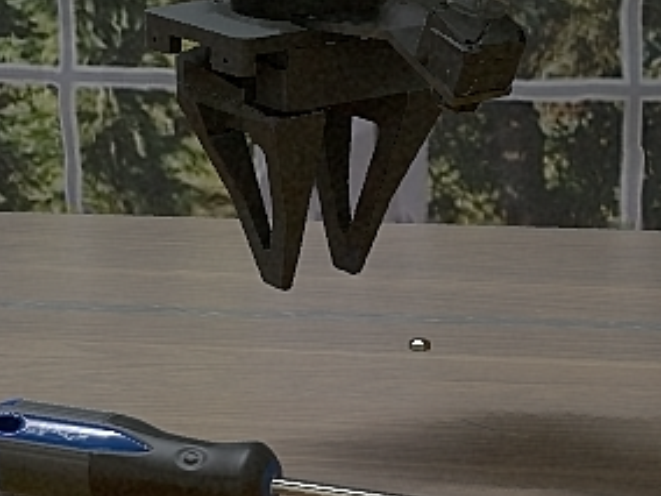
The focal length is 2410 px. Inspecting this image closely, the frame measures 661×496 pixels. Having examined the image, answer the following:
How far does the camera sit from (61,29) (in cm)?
143.8

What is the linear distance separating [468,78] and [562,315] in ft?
1.245

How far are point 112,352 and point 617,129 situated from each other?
409 mm

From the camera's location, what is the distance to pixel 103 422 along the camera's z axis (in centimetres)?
82.1

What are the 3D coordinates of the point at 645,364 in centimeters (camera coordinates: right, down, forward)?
(13.6, 5.0, 103.6)

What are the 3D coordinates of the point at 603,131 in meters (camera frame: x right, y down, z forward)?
(0.155, -0.066, 1.370)

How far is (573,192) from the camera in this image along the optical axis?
1382 mm

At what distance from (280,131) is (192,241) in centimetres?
53.7

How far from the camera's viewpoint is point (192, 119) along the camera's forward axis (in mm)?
870

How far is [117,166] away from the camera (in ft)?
4.741

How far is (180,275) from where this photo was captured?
4.107ft

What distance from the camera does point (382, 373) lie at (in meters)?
1.025

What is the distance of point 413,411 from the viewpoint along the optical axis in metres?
0.960
